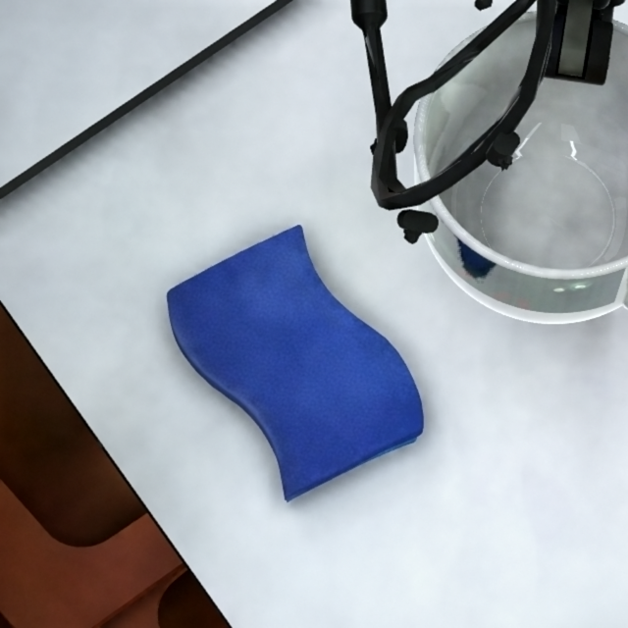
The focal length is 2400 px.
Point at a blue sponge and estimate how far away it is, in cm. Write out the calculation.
Location: (264, 335)
Opposite edges: (224, 259), (366, 461)
Size in the image = √((366 − 224)² + (461 − 259)²) = 247 px
Physical size ≈ 11.4 cm
Depth = focal length × physical size / size in the image = 2400 × 11.4 / 247 = 110.8 cm
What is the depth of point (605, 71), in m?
0.91
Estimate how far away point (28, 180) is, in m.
1.09
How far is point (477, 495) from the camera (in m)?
1.05
